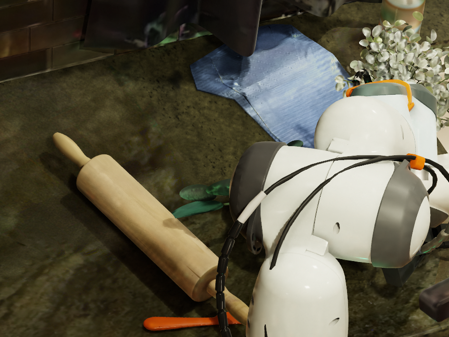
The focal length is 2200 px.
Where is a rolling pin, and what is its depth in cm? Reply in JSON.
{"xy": [163, 244], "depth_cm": 291.5}
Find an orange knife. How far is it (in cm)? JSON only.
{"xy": [159, 324], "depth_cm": 288.0}
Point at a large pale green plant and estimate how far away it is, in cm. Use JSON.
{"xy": [394, 39], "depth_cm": 297.0}
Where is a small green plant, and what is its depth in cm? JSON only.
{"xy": [187, 193], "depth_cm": 291.3}
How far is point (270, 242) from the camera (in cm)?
233.2
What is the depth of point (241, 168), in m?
2.35
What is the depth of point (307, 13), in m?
3.35
